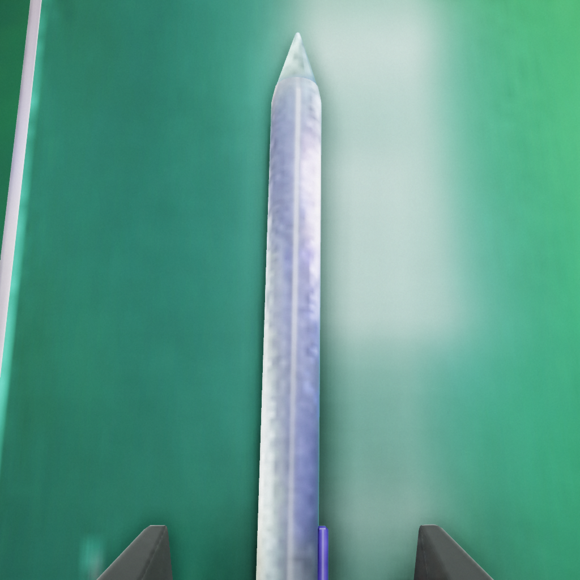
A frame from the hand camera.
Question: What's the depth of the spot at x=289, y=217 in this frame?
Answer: 4.8 inches

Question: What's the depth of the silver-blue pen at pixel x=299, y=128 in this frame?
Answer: 5.1 inches

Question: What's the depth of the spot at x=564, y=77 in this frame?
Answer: 5.7 inches

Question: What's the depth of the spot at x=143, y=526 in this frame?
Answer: 4.6 inches

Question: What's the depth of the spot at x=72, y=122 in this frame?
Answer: 5.6 inches

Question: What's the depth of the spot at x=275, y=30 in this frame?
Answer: 5.8 inches

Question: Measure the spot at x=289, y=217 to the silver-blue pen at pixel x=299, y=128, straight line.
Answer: 0.7 inches

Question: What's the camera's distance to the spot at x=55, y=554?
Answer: 4.6 inches

